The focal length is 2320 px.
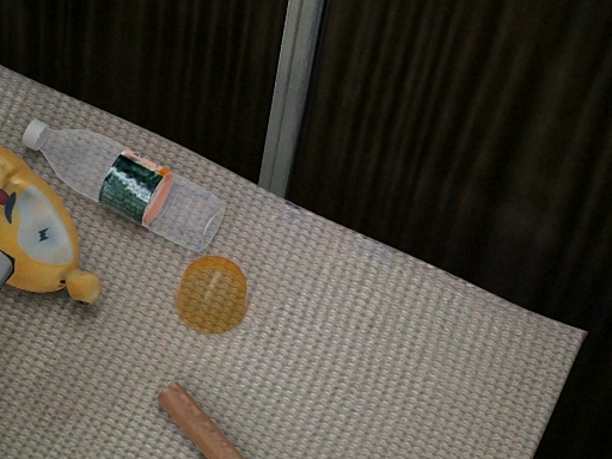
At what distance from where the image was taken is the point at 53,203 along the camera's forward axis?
7.661ft

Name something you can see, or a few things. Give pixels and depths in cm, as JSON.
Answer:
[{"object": "translucent orange container", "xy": [210, 303], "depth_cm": 234.1}, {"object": "brown stick", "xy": [172, 399], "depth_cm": 230.4}, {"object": "clear plastic bottle", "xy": [188, 203], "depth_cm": 237.6}]

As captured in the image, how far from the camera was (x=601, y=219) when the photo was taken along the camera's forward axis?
2517 mm

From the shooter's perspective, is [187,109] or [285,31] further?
[187,109]

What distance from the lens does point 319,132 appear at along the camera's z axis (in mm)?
2585

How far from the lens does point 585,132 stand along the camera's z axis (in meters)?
2.401

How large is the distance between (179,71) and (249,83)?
84mm

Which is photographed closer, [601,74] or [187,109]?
[601,74]

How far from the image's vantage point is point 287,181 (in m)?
2.692

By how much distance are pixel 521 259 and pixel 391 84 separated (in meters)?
0.303

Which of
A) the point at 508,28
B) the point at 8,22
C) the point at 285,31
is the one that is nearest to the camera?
the point at 508,28

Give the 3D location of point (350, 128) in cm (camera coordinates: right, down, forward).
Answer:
(4.9, -11.1, 255.6)

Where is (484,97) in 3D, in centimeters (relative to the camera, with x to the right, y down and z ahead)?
(18.6, -13.7, 241.7)

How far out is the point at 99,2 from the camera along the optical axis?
254.0cm

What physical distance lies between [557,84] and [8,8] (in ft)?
2.128

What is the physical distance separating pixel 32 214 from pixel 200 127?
16.08 inches

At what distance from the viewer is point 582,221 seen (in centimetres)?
253.3

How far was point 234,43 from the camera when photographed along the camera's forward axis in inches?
99.29
